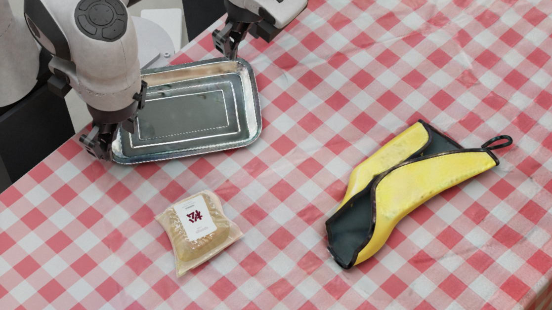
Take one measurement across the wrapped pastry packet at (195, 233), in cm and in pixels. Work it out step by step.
True size ≈ 9.9 cm
Edges: (175, 202), (211, 257)
Apparent size = √((211 - 175)² + (257 - 202)²) = 66 px
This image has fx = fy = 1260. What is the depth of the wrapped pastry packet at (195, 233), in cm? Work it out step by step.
Distance from the camera = focal length × true size / apparent size = 1260 × 9.9 / 66 = 189.0 cm
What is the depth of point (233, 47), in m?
1.98
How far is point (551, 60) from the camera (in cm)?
209.3
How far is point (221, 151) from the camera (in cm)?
200.4
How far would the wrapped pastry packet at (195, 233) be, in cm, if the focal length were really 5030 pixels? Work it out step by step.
Distance from the camera = focal length × true size / apparent size = 5030 × 9.9 / 66 = 754.5 cm
